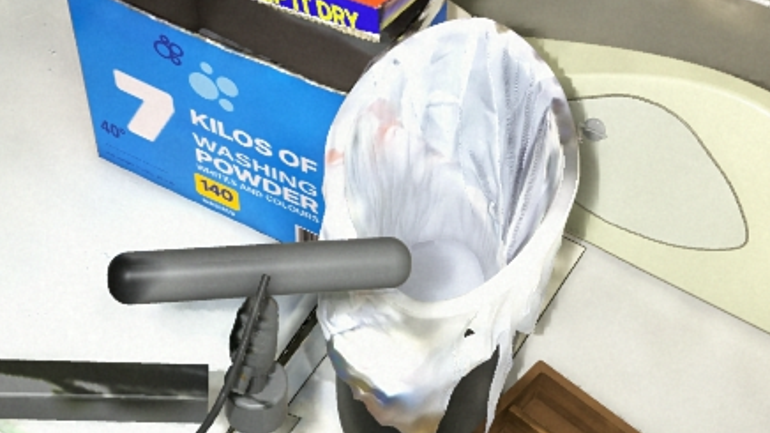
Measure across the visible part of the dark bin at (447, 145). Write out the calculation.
True size ≈ 17.8 cm
Edge pixels: (325, 213), (549, 281)
Size in the image = √((549 - 325)² + (281 - 213)²) = 234 px
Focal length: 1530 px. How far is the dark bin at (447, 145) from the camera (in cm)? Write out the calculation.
Distance = focal length · true size / size in the image = 1530 · 17.8 / 234 = 116.4 cm
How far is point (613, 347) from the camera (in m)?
1.352
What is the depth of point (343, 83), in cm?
144.4
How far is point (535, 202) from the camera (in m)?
1.175
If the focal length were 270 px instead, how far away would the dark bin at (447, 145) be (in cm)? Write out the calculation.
Distance = focal length · true size / size in the image = 270 · 17.8 / 234 = 20.5 cm
